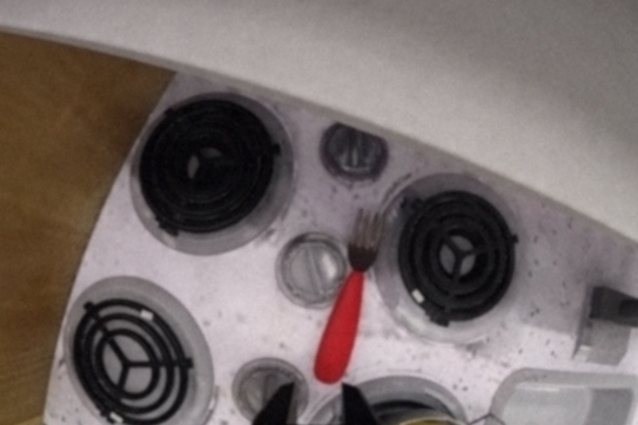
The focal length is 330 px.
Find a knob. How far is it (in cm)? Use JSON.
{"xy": [320, 256], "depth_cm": 22.4}
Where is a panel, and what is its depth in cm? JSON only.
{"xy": [39, 418], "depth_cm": 15.3}
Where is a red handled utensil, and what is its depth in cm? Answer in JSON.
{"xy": [337, 332], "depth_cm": 20.2}
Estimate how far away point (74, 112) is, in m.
0.161
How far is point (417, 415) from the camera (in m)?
0.175
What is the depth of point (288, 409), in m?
0.109
